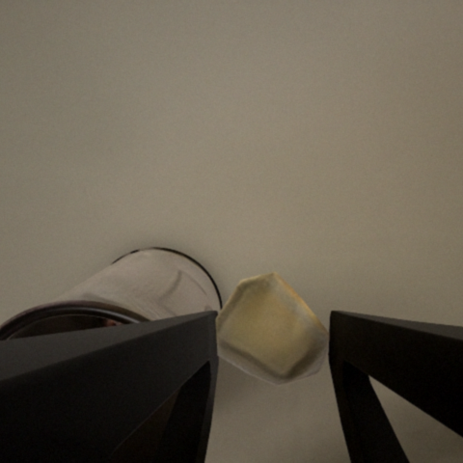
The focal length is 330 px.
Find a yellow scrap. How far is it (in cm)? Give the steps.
Location: (289, 335)
Edge pixels: (249, 374), (299, 296)
Span in pixels = sqrt((299 - 249)^2 + (374 - 296)^2) = 93 px
Real span ≈ 2.5 cm
Depth = focal length * real span / span in pixels = 330 * 2.5 / 93 = 8.9 cm
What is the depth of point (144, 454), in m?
0.16
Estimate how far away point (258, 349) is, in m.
0.09
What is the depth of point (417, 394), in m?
0.04
